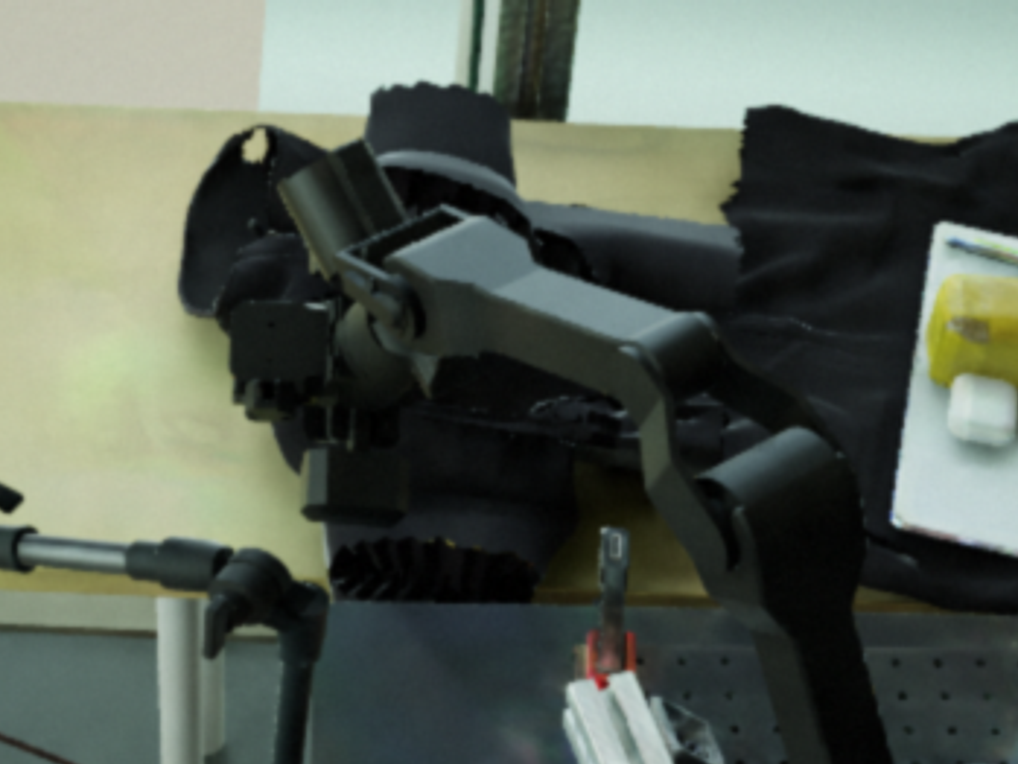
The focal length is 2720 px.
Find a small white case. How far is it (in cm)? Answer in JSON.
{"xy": [984, 412], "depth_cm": 176.1}
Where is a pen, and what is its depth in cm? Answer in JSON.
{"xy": [1001, 258], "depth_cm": 188.6}
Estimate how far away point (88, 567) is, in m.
1.40
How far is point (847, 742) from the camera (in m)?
1.31
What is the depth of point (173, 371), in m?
1.83
